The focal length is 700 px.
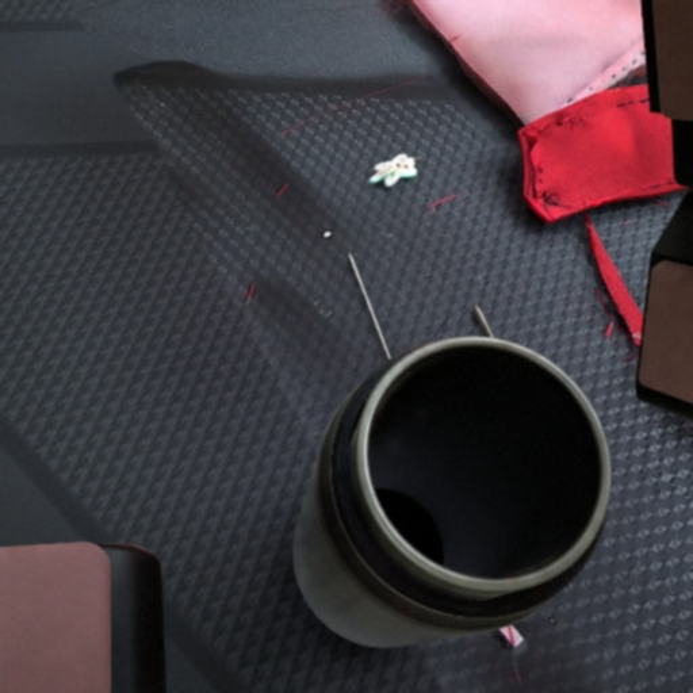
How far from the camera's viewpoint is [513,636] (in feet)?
0.663

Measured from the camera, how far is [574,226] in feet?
0.857

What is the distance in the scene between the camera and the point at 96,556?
7.3 centimetres

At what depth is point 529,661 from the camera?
20.2 centimetres

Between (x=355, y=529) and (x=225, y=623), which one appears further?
(x=225, y=623)

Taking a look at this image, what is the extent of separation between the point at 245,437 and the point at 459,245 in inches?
4.09

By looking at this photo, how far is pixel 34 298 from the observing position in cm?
23.9

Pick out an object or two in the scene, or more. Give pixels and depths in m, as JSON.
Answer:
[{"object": "thin red offcut", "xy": [605, 263], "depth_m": 0.253}, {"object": "small white ornament", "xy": [399, 171], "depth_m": 0.262}]

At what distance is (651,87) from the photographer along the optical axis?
0.259 ft

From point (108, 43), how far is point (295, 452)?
7.35 inches

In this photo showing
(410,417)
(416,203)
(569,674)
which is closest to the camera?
(410,417)

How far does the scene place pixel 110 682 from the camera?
2.64 inches

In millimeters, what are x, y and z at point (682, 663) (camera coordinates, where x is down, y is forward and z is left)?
(93, 204, -98)

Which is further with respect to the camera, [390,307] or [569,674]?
[390,307]

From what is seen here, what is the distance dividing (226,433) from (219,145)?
114 mm

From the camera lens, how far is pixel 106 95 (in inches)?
10.79

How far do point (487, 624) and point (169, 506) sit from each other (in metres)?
0.139

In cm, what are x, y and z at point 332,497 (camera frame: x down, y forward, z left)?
(2.2, 10.0, 0.2)
